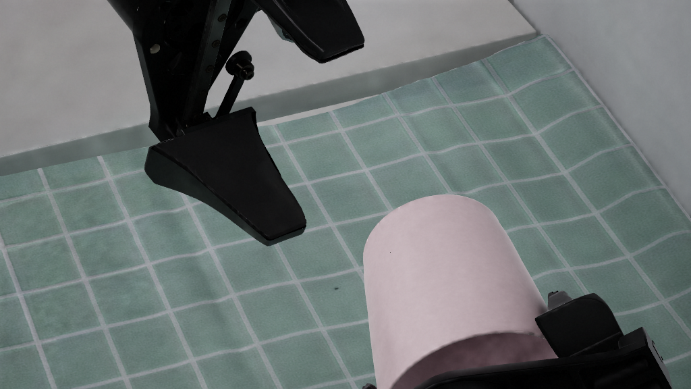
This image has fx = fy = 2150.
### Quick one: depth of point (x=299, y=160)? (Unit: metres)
1.37 m

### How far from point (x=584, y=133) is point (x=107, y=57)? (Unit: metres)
0.34 m

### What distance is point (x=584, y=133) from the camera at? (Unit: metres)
1.37 m

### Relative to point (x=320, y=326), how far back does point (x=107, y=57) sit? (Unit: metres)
0.24 m

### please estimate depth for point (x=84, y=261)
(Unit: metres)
1.29 m

